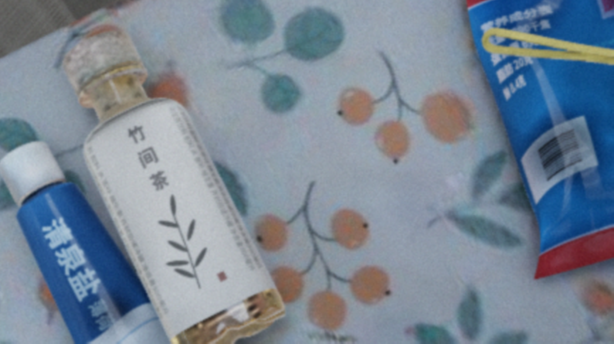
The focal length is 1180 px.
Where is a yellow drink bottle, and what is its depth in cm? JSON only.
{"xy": [209, 242], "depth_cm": 59.7}
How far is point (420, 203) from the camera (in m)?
0.655
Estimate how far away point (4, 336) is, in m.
0.655
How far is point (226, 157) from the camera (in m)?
0.668
